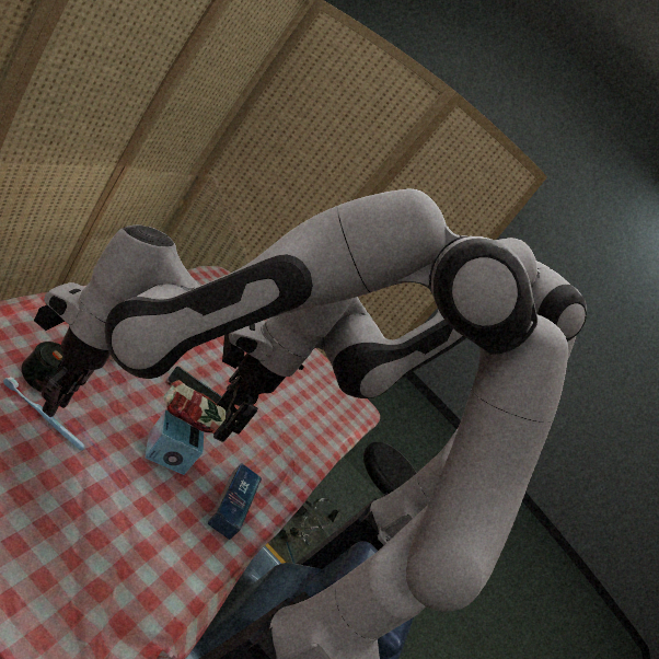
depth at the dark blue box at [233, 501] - 0.91 m.
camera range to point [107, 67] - 1.10 m.
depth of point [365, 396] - 0.83 m.
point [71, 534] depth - 0.67 m.
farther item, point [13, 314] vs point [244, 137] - Point [244, 137].
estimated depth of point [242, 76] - 1.65 m.
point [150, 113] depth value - 1.33 m.
